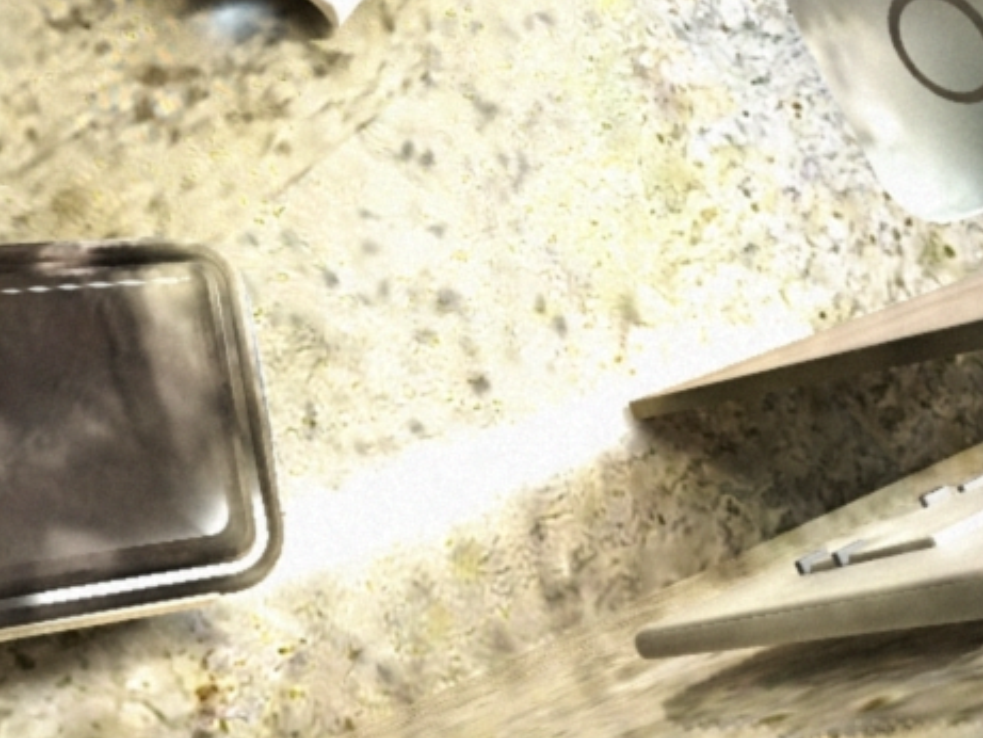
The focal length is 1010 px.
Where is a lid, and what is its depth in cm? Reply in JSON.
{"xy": [99, 391], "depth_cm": 30.8}
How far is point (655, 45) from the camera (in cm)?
51.1
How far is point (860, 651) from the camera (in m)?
0.176
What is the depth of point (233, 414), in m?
0.317
